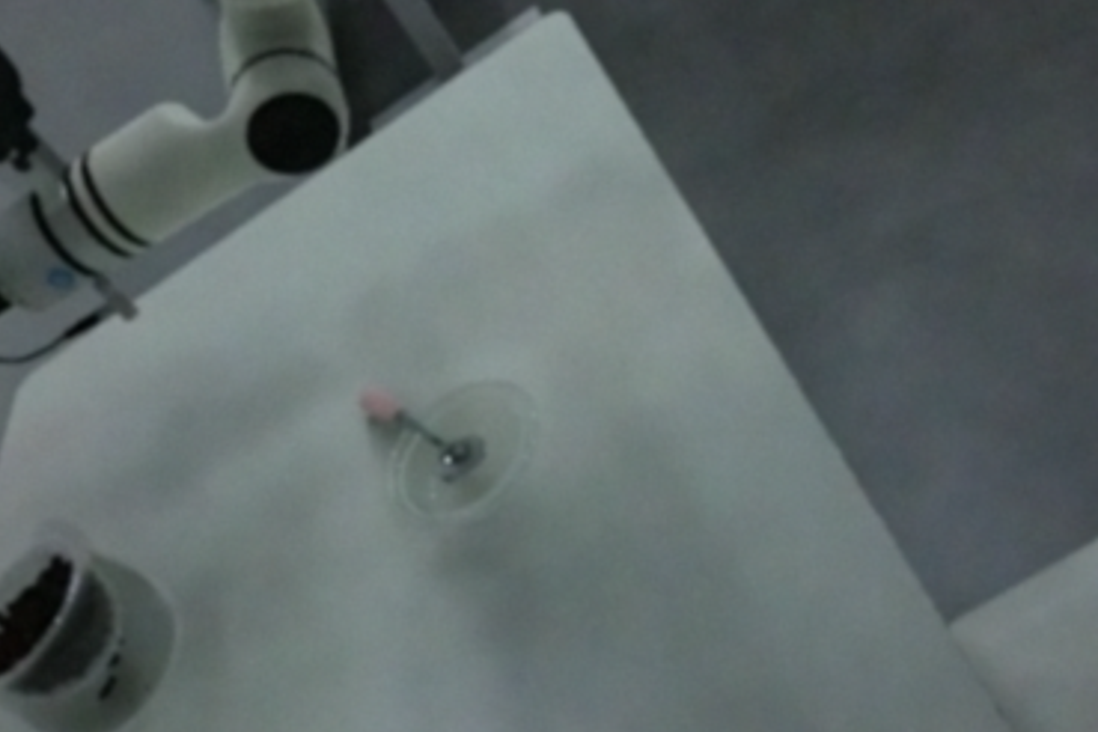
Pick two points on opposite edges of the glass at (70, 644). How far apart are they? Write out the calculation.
Physical size ≈ 10.0 cm
Endpoints: (17, 724), (125, 562)
Size in the image = √((125 - 17)² + (724 - 562)²) = 195 px
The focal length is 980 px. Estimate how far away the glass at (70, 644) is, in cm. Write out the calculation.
Depth = focal length × physical size / size in the image = 980 × 10.0 / 195 = 50.3 cm
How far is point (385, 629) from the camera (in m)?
0.49
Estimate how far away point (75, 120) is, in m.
1.36
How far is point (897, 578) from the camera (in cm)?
36.0
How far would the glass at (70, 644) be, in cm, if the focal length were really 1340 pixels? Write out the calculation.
Depth = focal length × physical size / size in the image = 1340 × 10.0 / 195 = 68.7 cm
